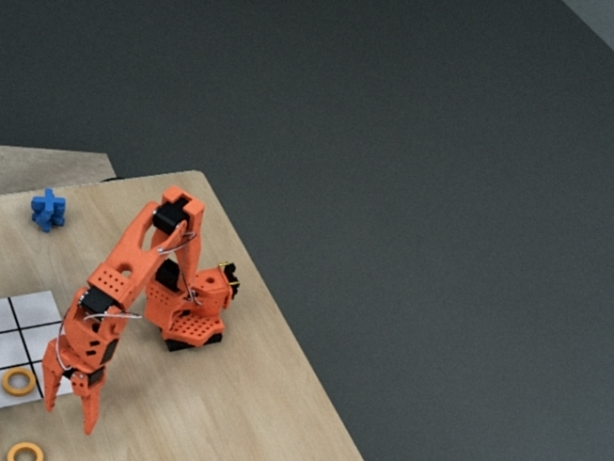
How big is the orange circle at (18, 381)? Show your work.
Actual size ≈ 4.2 cm
Opposite edges: (2, 381), (35, 381)
Apparent size = 35 - 2 = 33 px
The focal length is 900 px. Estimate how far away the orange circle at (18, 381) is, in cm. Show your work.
Depth = focal length × actual size / apparent size = 900 × 4.2 / 33 = 114.5 cm
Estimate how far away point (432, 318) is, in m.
2.461
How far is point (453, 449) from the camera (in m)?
2.192
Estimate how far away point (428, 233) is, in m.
2.683
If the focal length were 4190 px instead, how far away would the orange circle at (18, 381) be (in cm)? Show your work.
Depth = focal length × actual size / apparent size = 4190 × 4.2 / 33 = 533.3 cm
